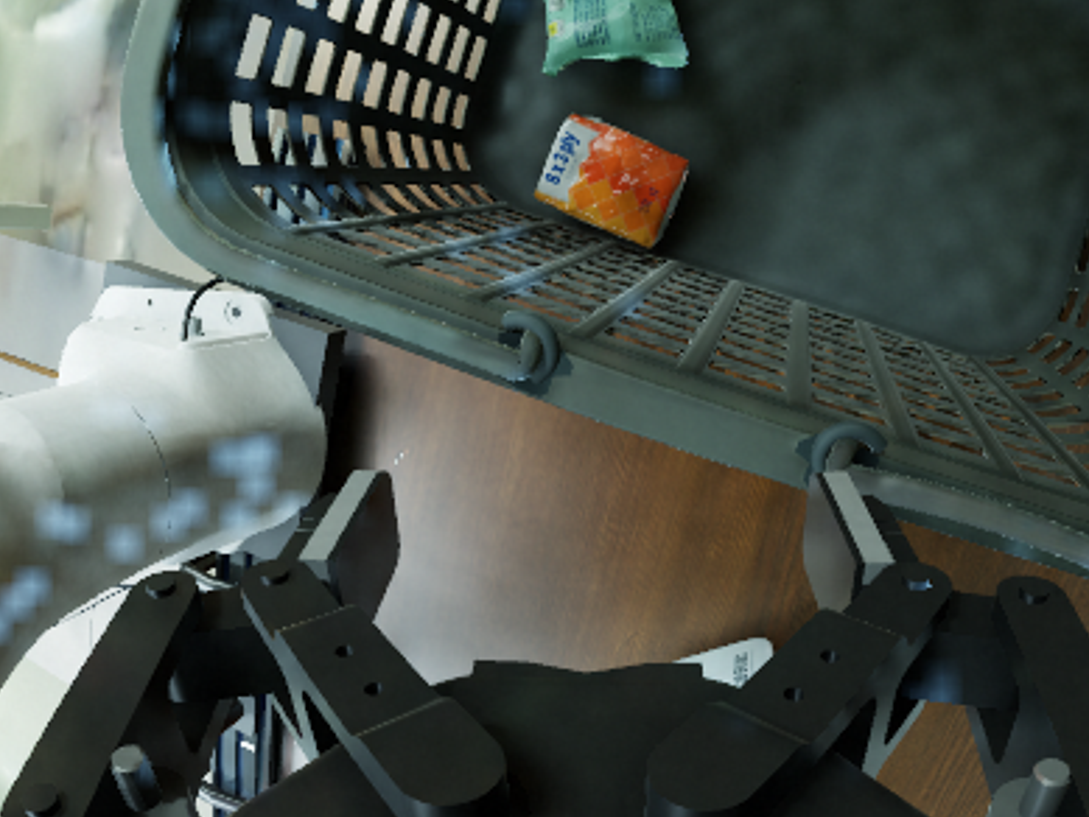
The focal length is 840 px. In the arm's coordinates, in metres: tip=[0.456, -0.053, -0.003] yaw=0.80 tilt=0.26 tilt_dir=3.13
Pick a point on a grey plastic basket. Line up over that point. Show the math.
Grey plastic basket: at (956, 65)
Going straight down, the gripper lands at: (650, 429)
Gap right in the image ≈ 0.139 m
Gap up in the image ≈ 0.159 m
Image right, in the arm's axes = (cos(yaw), sin(yaw)) = (cos(0.80), sin(0.80)) = (0.697, 0.717)
Image up, in the arm's axes = (-sin(yaw), cos(yaw)) = (-0.717, 0.697)
Move = gap right * image right + gap up * image up = 0.139 * (0.697, 0.717) + 0.159 * (-0.717, 0.697) = (-0.017, 0.210) m
New position = tip + move = (0.456, -0.053) + (-0.017, 0.210) = (0.439, 0.157) m
Length of the move = sqrt((-0.017)^2 + 0.210^2) = 0.211 m
Already lined up (within 0.02 m)? 0.211 >= 0.02, so no
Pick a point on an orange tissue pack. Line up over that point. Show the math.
Orange tissue pack: at (575, 177)
Going straight down, the gripper lands at: (650, 429)
Gap right in the image ≈ -0.076 m
Gap up in the image ≈ 0.090 m
Image right, in the arm's axes = (cos(yaw), sin(yaw)) = (cos(0.80), sin(0.80)) = (0.697, 0.717)
Image up, in the arm's axes = (-sin(yaw), cos(yaw)) = (-0.717, 0.697)
Move = gap right * image right + gap up * image up = -0.076 * (0.697, 0.717) + 0.090 * (-0.717, 0.697) = (-0.118, 0.008) m
New position = tip + move = (0.456, -0.053) + (-0.118, 0.008) = (0.338, -0.045) m
Length of the move = sqrt((-0.118)^2 + 0.008^2) = 0.118 m
Already lined up (within 0.02 m)? 0.118 >= 0.02, so no
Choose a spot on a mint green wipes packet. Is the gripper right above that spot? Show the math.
Mint green wipes packet: at (592, 9)
Going straight down, the gripper lands at: (650, 429)
Gap right in the image ≈ -0.065 m
Gap up in the image ≈ 0.183 m
Image right, in the arm's axes = (cos(yaw), sin(yaw)) = (cos(0.80), sin(0.80)) = (0.697, 0.717)
Image up, in the arm's axes = (-sin(yaw), cos(yaw)) = (-0.717, 0.697)
Move = gap right * image right + gap up * image up = -0.065 * (0.697, 0.717) + 0.183 * (-0.717, 0.697) = (-0.177, 0.081) m
New position = tip + move = (0.456, -0.053) + (-0.177, 0.081) = (0.279, 0.028) m
Length of the move = sqrt((-0.177)^2 + 0.081^2) = 0.195 m
Lined up (within 0.02 m)? 0.195 >= 0.02, so no
